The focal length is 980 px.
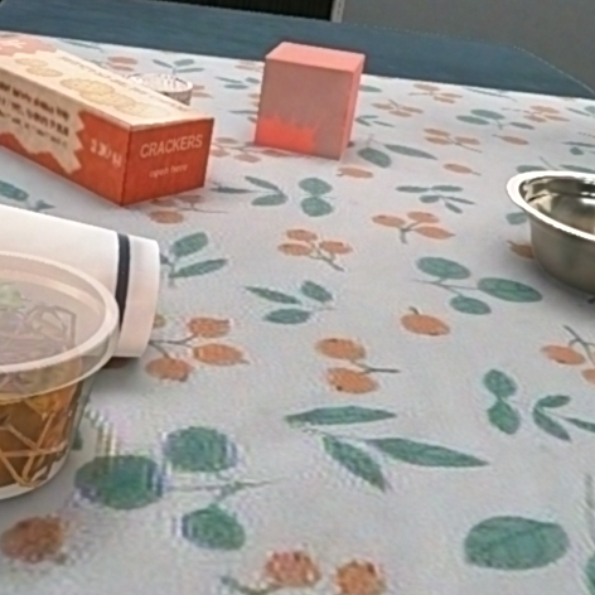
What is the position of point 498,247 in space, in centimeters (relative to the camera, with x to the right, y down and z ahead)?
(12.7, -3.2, 63.4)

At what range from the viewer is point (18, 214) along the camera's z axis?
0.402 metres

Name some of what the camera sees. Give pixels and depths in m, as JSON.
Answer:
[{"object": "orange block", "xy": [314, 124], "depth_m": 0.745}]

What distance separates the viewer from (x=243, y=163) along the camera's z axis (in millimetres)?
713

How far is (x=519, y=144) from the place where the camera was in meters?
0.886

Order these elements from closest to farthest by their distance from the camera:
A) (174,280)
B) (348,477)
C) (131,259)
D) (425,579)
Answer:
(425,579) < (348,477) < (131,259) < (174,280)

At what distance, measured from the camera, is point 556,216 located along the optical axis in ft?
2.110

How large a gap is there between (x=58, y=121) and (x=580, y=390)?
35.6 centimetres

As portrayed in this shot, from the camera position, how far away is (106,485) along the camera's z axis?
352 mm

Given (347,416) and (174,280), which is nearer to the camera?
(347,416)

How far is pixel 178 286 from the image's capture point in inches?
20.10

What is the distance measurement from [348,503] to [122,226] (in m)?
0.265

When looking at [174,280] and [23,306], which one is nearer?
[23,306]

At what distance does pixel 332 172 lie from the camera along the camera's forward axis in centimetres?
72.5

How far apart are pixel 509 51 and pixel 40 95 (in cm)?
88.1

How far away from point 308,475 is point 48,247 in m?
0.138

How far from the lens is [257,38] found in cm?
117.5

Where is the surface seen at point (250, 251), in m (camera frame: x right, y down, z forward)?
(-0.028, -0.027, 0.567)
